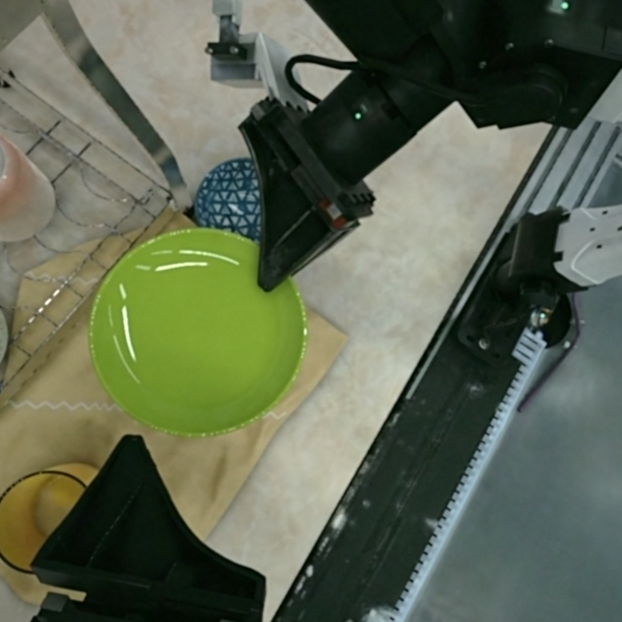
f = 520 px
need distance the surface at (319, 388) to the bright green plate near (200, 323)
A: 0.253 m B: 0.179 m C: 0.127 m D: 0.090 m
A
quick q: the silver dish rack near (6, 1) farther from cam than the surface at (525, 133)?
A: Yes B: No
B
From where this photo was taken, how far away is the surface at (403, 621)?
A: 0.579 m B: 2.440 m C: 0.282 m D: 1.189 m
A
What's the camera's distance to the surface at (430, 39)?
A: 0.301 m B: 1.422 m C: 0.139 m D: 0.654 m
A
